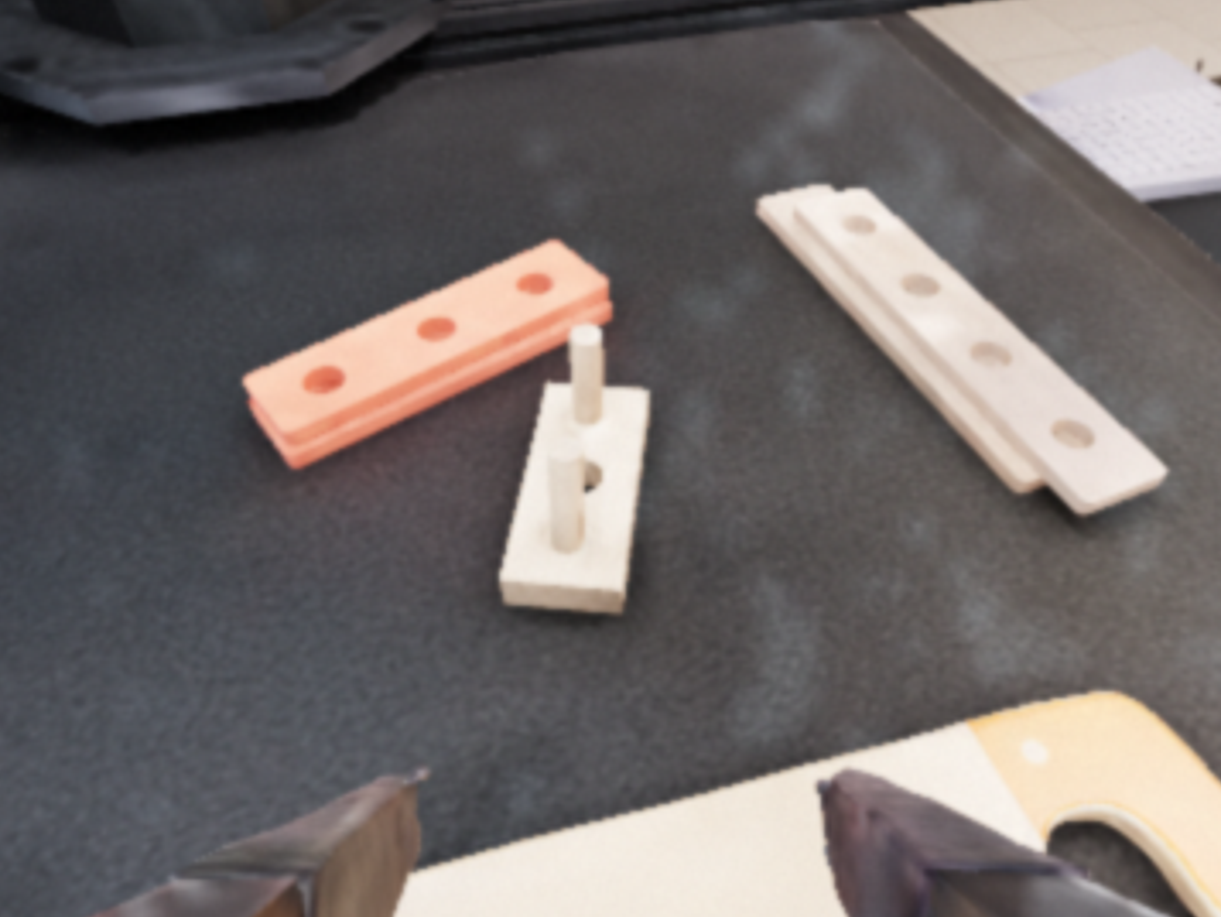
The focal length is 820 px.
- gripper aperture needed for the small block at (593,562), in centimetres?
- roughly 2.9 cm
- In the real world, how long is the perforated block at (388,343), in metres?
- roughly 0.108 m
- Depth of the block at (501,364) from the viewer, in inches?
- roughly 9.7 in
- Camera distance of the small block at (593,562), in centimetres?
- roughly 19.5 cm
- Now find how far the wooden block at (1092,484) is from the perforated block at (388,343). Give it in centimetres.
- roughly 19.6 cm
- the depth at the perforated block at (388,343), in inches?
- roughly 9.5 in
